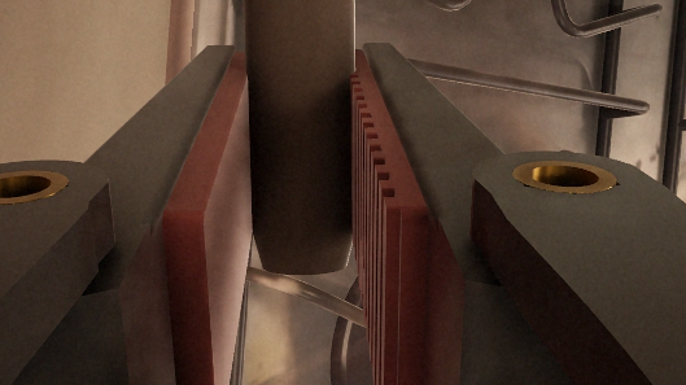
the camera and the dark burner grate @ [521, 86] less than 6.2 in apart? No.
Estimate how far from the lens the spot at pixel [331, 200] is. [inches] Maybe 4.2 in.
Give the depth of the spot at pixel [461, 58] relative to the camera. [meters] It's about 0.367 m away.
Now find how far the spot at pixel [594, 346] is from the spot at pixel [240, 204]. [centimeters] Estimated: 6.3 cm.
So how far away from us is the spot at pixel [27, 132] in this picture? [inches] The camera is 20.7 in from the spot at pixel [27, 132].
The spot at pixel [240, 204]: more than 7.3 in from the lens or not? No.
